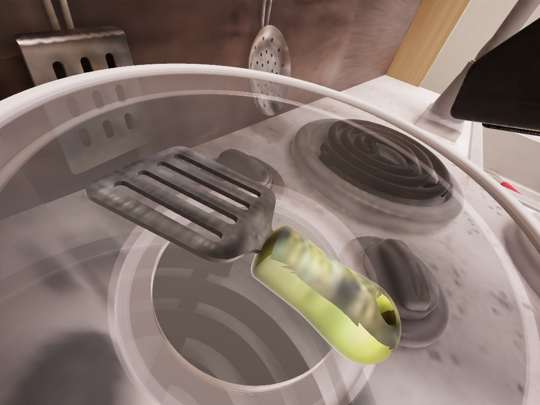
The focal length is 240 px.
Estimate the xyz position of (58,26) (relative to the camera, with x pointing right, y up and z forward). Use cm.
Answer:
(-6.7, 5.6, 7.5)

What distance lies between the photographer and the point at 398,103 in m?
0.35

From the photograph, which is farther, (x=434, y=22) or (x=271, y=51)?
(x=434, y=22)

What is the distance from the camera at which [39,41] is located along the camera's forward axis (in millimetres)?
73

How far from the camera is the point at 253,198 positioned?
0.07 m

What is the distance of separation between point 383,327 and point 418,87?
21.91 inches

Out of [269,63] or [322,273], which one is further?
[269,63]

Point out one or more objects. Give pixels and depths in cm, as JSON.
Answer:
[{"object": "slotted spatula", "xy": [328, 295], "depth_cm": 5.9}, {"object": "metal skimmer spoon", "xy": [266, 31], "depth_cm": 14.5}, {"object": "hanging slotted turner", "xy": [94, 42], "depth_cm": 8.1}]

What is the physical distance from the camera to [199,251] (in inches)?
2.07

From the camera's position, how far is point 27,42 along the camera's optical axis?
7.1 centimetres

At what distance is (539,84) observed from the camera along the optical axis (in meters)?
0.04

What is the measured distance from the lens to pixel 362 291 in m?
0.06

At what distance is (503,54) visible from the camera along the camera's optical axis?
0.160ft

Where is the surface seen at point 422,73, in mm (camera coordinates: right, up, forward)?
(292, 249, 453)

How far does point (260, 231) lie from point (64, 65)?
0.09 meters

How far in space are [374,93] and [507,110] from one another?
1.214 feet

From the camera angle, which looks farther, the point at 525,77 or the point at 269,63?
the point at 269,63

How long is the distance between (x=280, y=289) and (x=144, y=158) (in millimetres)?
57
